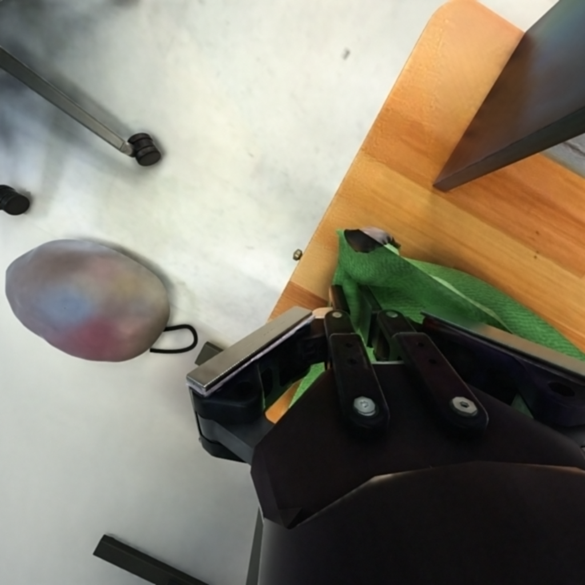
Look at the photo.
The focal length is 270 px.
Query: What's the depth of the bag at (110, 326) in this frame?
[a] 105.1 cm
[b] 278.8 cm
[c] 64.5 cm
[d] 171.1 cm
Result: c
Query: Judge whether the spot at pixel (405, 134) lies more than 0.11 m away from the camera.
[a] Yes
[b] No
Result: a
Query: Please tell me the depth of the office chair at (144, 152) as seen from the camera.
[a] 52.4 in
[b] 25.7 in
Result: b
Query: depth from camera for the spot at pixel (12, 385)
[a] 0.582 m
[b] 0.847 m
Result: b
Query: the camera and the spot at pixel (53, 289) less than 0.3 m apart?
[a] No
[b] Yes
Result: a
